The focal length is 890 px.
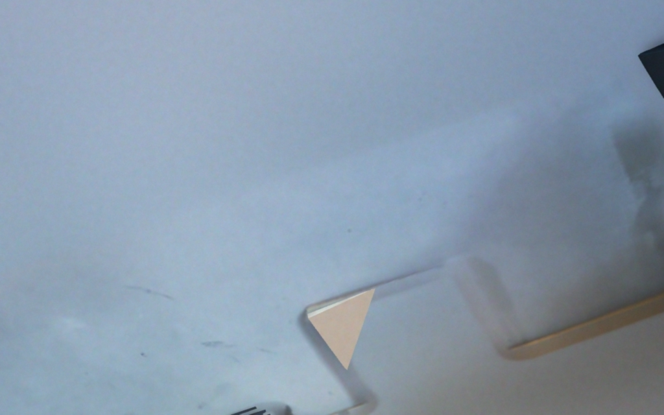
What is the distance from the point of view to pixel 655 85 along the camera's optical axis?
2.042ft

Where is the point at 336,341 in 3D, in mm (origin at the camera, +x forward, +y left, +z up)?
(753, -4, -114)

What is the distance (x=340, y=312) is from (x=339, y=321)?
0.036 ft

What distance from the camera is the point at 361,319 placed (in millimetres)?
742

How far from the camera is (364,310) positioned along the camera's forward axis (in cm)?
73.6

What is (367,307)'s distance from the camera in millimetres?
735

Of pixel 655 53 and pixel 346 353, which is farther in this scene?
pixel 346 353

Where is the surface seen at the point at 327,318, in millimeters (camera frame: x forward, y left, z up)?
(736, 4, -93)

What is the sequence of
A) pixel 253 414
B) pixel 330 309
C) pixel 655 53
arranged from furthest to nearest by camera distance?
pixel 253 414 > pixel 330 309 > pixel 655 53

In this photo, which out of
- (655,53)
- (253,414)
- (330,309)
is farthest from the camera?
(253,414)

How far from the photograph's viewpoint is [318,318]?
28.92 inches

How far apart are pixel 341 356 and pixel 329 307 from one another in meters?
0.058

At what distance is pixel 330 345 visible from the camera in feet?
2.478

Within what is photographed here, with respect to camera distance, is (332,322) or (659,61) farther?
(332,322)

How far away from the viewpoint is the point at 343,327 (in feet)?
2.443

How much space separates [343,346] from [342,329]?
2.0 centimetres

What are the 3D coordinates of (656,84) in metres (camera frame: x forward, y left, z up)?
(0.622, -0.228, 0.086)

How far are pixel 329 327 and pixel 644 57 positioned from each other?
0.327m

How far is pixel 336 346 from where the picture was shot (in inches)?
29.81

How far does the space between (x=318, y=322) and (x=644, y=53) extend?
330mm

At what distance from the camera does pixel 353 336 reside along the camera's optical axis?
0.752 m

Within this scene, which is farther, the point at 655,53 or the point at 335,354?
the point at 335,354

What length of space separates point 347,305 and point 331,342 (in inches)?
1.70
